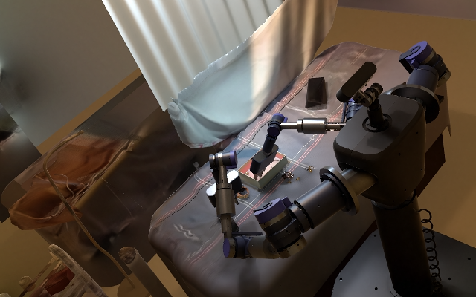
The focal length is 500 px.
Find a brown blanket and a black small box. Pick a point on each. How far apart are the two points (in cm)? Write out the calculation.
Brown blanket: at (78, 165), depth ≈ 310.7 cm
Black small box: at (314, 100), depth ≈ 266.8 cm
Difference across the image ≈ 143.3 cm
Depth difference = 310.7 - 266.8 = 43.9 cm
Straight-line distance = √(difference across the image² + depth difference²) = √(143.3² + 43.9²) = 149.9 cm
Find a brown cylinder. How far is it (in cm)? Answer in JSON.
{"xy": [150, 285], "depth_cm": 254.6}
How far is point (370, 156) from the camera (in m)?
1.484
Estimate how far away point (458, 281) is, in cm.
206.9
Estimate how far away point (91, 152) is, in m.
3.195
